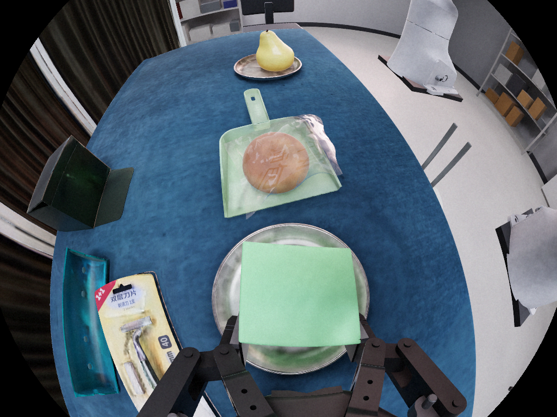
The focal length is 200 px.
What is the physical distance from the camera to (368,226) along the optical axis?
0.201 m

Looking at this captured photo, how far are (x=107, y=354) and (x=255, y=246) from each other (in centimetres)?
23.8

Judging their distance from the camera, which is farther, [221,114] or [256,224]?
[221,114]

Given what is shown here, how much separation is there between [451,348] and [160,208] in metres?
0.383

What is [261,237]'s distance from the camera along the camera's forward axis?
0.624 ft

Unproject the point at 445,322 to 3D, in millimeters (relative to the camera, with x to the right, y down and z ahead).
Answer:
(186, 127, 146)

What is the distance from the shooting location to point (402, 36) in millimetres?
286

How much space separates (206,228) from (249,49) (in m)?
0.487

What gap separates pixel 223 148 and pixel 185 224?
0.332 ft

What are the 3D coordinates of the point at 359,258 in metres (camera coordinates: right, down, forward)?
(0.081, 0.049, 0.187)

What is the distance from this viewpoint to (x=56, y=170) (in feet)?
0.483

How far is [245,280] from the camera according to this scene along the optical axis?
0.356ft

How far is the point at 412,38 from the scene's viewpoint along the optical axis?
26.0 cm

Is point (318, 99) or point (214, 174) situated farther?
point (318, 99)

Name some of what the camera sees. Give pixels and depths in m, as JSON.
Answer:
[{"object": "packaged razor", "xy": [152, 351], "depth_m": 0.139}, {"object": "wrapped bun", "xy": [297, 141], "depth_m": 0.191}, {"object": "green block", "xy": [308, 289], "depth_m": 0.107}, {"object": "yellow pear", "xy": [269, 46], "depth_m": 0.289}]

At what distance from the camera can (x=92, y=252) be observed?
7.58 inches

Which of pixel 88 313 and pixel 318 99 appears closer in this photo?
pixel 88 313

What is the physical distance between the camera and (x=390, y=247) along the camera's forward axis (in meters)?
0.189
